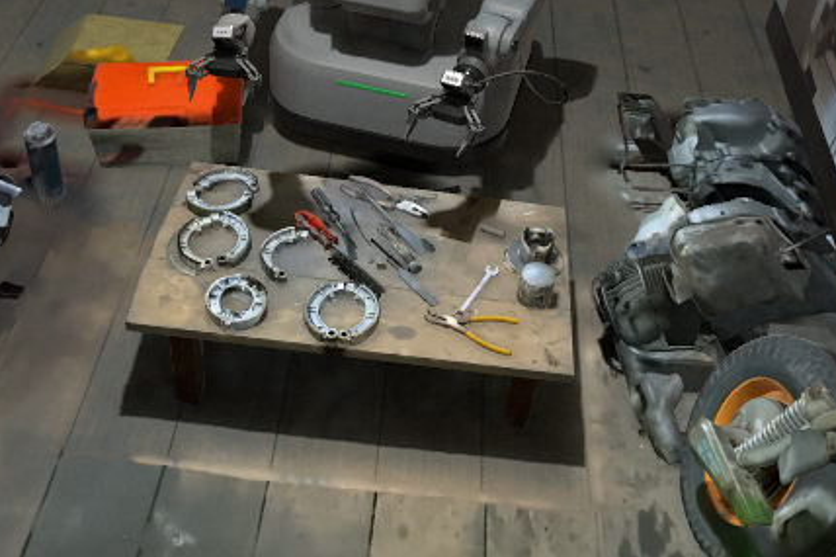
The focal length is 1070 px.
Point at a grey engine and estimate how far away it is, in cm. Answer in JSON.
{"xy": [747, 282], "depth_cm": 184.6}
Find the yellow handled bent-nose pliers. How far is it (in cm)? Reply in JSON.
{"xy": [446, 321], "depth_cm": 178.7}
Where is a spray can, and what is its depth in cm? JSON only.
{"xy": [40, 135], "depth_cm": 224.7}
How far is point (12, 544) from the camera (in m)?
1.725
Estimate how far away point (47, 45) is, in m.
2.881
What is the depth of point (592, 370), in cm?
201.6
